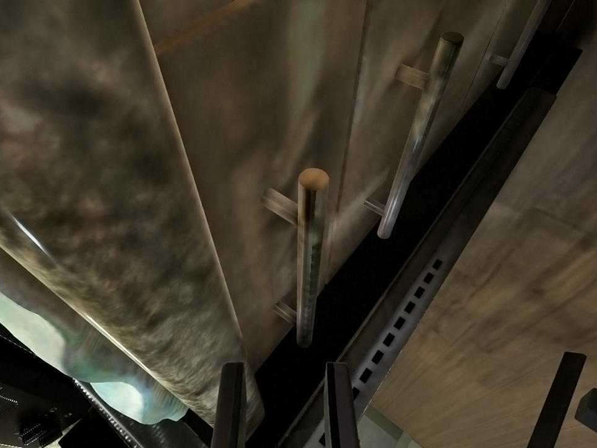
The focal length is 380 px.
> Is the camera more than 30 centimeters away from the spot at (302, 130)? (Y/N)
N
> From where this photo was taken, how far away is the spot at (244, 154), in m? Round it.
That's 0.15 meters.
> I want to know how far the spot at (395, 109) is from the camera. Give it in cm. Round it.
The spot at (395, 109) sits about 27 centimeters away.
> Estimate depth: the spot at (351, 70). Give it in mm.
About 185 millimeters.
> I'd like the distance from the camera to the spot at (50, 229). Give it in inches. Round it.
The depth is 2 inches.
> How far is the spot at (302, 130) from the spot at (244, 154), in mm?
It comes to 40 millimeters.
